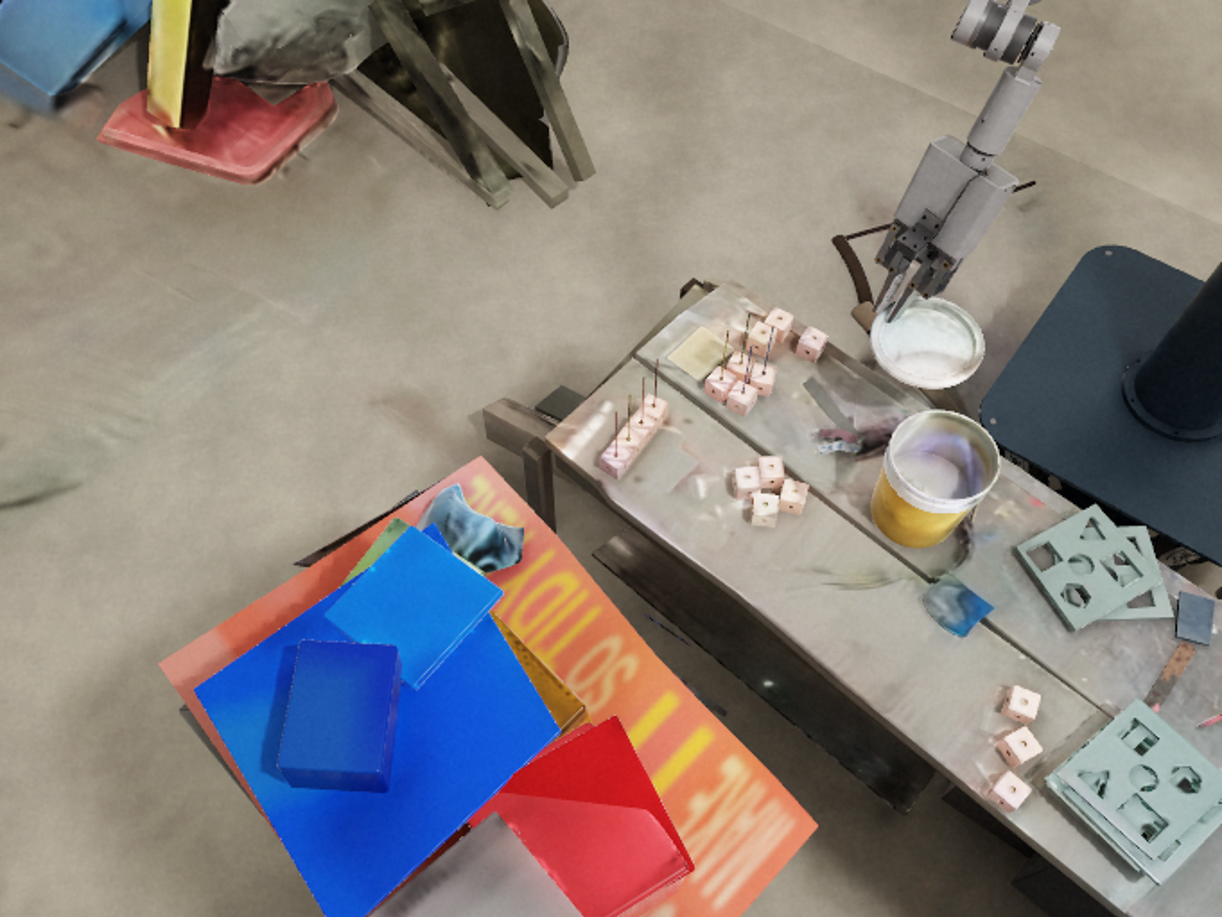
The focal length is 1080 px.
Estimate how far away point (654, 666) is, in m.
1.137
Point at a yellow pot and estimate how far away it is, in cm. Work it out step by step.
Position in the image: (951, 463)
Edges: (900, 545), (964, 416)
Apparent size = sqrt((964 - 900)^2 + (545 - 416)^2) = 144 px
Actual size ≈ 16.9 cm
Distance = focal length * actual size / apparent size = 1080 * 16.9 / 144 = 126.8 cm
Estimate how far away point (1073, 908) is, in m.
1.629
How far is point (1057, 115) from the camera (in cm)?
254.1
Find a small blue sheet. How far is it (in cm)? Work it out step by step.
Position in the image: (942, 596)
Edges: (933, 582), (975, 624)
Apparent size = sqrt((975 - 933)^2 + (624 - 582)^2) = 59 px
Actual size ≈ 6.7 cm
Distance = focal length * actual size / apparent size = 1080 * 6.7 / 59 = 122.6 cm
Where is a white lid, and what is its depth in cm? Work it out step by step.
Position in the image: (930, 358)
Edges: (870, 337), (985, 348)
Apparent size = sqrt((985 - 870)^2 + (348 - 337)^2) = 116 px
Actual size ≈ 13.4 cm
Distance = focal length * actual size / apparent size = 1080 * 13.4 / 116 = 124.8 cm
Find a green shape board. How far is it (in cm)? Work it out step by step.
Position in the image: (1063, 537)
Edges: (1059, 524), (1118, 606)
Apparent size = sqrt((1118 - 1059)^2 + (606 - 524)^2) = 101 px
Actual size ≈ 11.5 cm
Distance = focal length * actual size / apparent size = 1080 * 11.5 / 101 = 123.0 cm
